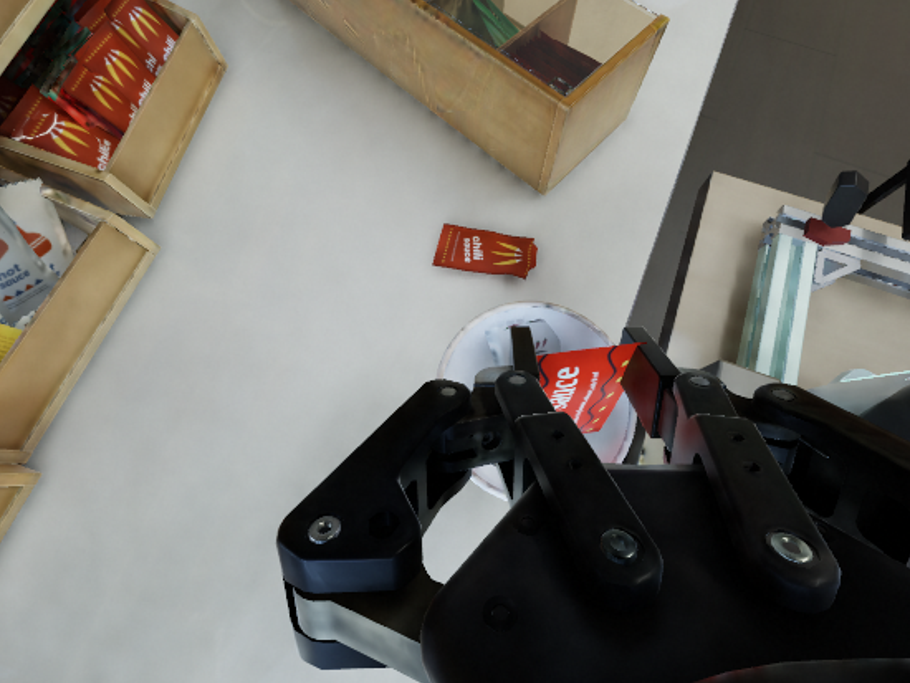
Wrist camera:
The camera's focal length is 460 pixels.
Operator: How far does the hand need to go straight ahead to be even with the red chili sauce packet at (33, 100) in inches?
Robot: Approx. 6.7 inches.
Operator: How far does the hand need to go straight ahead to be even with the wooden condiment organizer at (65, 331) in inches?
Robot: Approx. 4.3 inches.
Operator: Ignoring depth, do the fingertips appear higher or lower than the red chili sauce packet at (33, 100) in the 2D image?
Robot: The fingertips are lower in the 2D image.
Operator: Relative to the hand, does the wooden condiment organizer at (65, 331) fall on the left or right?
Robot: Left, as far as I can tell.
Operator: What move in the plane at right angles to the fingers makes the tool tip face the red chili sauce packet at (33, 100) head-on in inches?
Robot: Go 13.2 inches left and 3.8 inches up.
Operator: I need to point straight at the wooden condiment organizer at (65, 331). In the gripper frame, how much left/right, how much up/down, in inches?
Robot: It's 12.0 inches left and 1.8 inches down in the gripper's frame.
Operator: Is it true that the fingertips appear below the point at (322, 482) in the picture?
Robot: No.
